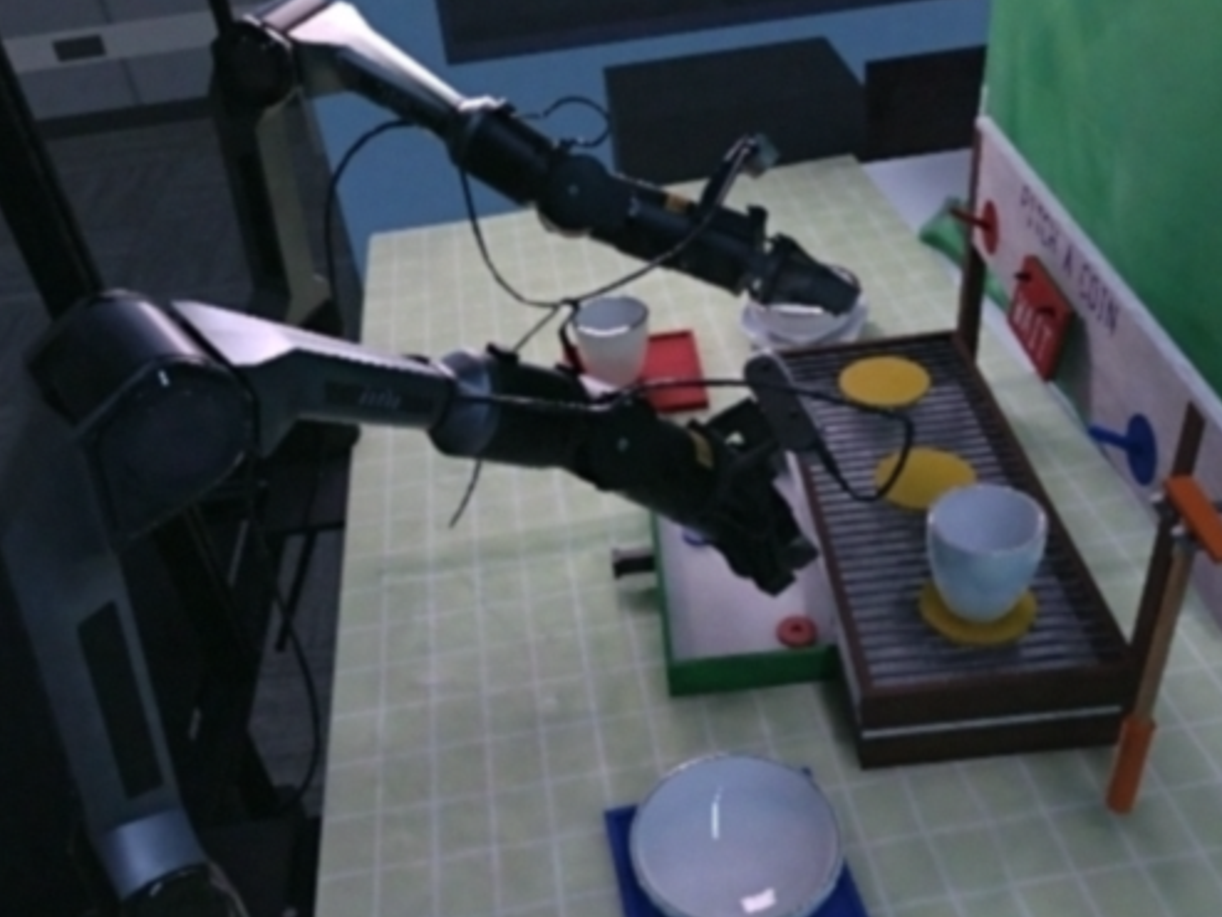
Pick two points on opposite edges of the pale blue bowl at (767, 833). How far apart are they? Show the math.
Actual size ≈ 12.6 cm
Edge pixels: (630, 847), (842, 847)
Size in pixels = 842 − 630 = 212 px
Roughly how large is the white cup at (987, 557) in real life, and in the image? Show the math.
Actual size ≈ 9.1 cm
Edge pixels: (987, 483), (987, 621)
Size in pixels = 621 − 483 = 138 px
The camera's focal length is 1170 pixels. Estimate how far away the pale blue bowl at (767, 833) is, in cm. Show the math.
Depth = focal length × actual size / size in pixels = 1170 × 12.6 / 212 = 69.5 cm
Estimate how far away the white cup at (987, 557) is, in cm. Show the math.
Depth = focal length × actual size / size in pixels = 1170 × 9.1 / 138 = 77.2 cm
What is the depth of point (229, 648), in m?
0.961
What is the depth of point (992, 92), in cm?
123.6
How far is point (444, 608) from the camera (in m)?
0.961
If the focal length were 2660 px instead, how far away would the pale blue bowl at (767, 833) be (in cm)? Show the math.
Depth = focal length × actual size / size in pixels = 2660 × 12.6 / 212 = 158.1 cm
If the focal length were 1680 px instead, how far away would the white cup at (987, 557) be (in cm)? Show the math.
Depth = focal length × actual size / size in pixels = 1680 × 9.1 / 138 = 110.8 cm
